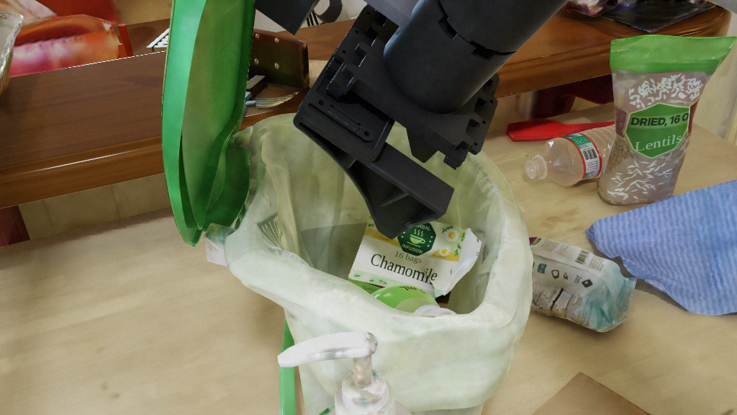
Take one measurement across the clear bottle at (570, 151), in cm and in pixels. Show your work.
Actual size ≈ 6.5 cm
Opposite edges: (566, 135), (578, 181)
Size in the image = √((578 − 566)² + (181 − 135)²) = 48 px
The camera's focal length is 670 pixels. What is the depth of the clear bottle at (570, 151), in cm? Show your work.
Depth = focal length × actual size ÷ size in the image = 670 × 6.5 ÷ 48 = 90.7 cm
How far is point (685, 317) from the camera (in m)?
0.68
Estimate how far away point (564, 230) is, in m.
0.81
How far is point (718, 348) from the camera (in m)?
0.64
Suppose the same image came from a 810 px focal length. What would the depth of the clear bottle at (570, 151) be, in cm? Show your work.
Depth = focal length × actual size ÷ size in the image = 810 × 6.5 ÷ 48 = 109.7 cm
